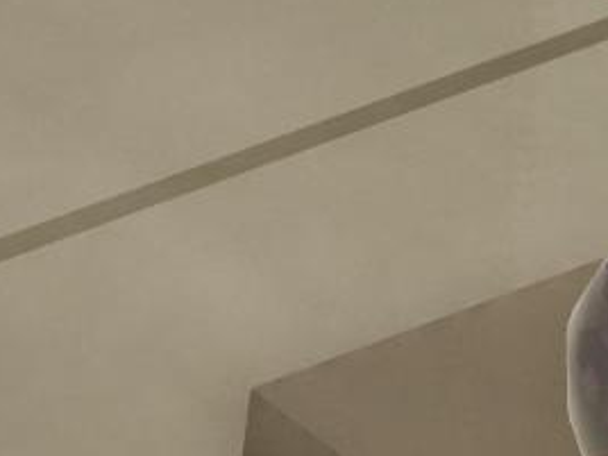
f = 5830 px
camera-to-surface at (182, 159) distance	65 cm
dist the surface at (46, 298) to the surface at (182, 159)	3 cm
depth to the surface at (427, 382)	60 cm
the surface at (522, 3) depth	69 cm
camera-to-surface at (554, 341) distance	61 cm
d(the surface at (522, 3), the surface at (554, 341))	9 cm
